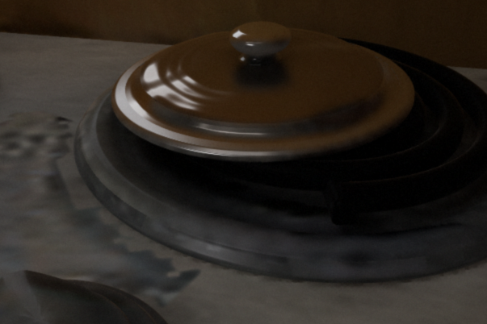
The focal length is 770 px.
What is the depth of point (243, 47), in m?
0.20
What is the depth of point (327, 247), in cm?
16.7
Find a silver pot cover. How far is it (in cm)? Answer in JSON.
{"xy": [297, 105], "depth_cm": 18.6}
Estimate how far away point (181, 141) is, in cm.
18.4
